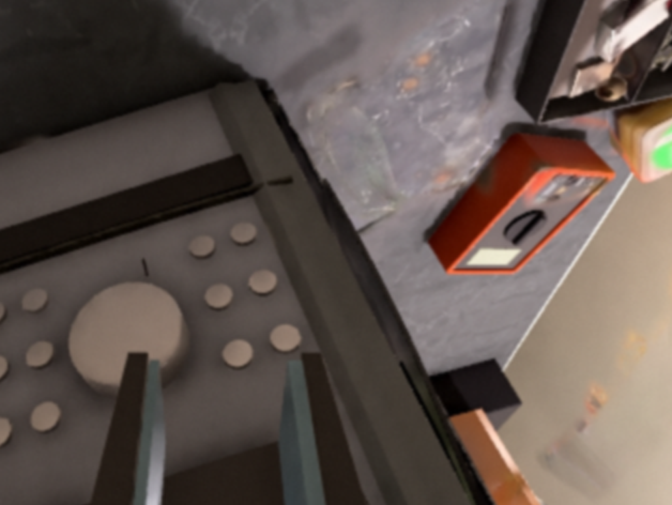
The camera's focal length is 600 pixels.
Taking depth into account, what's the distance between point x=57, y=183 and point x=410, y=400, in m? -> 0.186
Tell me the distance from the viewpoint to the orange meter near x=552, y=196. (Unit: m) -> 0.450
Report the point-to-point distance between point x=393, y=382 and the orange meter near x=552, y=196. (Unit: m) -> 0.281
